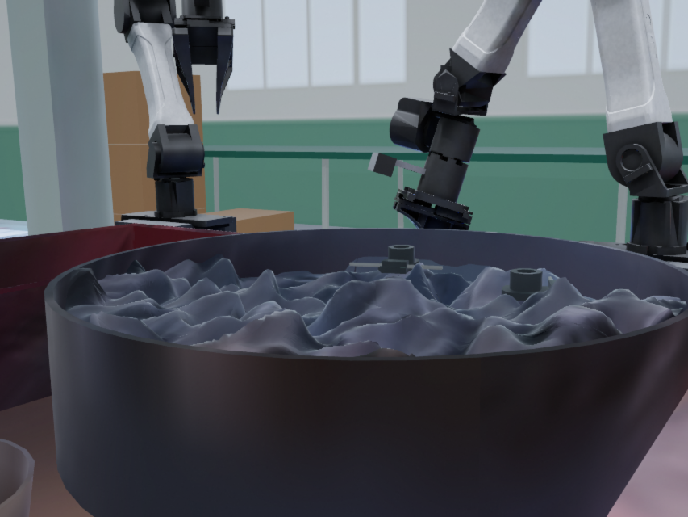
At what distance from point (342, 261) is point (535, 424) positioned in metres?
0.21

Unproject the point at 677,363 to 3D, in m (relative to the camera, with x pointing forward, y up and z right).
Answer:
(0.189, -0.026, 0.082)

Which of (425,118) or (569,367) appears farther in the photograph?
(425,118)

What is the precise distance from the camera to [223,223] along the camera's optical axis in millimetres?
1257

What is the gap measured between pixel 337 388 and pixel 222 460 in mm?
32

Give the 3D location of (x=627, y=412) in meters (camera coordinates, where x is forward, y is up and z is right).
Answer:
(0.176, -0.035, 0.065)

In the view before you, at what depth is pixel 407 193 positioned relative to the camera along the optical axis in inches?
40.27

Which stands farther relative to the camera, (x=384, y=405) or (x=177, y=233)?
(x=177, y=233)

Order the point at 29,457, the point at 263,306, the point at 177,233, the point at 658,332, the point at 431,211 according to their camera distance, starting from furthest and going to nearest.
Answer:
the point at 431,211, the point at 177,233, the point at 263,306, the point at 658,332, the point at 29,457

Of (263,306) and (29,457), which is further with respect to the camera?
(263,306)

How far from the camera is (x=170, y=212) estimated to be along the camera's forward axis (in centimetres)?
127.2

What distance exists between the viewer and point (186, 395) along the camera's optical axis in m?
0.17

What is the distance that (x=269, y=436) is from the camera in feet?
0.54

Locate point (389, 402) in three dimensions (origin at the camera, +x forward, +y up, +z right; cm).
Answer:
(16.0, -3.0, 0.9)

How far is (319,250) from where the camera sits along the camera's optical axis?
0.36 metres

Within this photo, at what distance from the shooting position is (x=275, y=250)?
0.36 m

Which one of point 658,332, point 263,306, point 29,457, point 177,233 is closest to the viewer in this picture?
point 29,457

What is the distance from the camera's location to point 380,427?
6.35 inches

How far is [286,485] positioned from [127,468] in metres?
0.04

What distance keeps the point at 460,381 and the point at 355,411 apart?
23mm

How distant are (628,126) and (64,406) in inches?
30.45

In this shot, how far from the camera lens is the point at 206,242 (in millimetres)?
340

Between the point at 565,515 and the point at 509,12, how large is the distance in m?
0.86
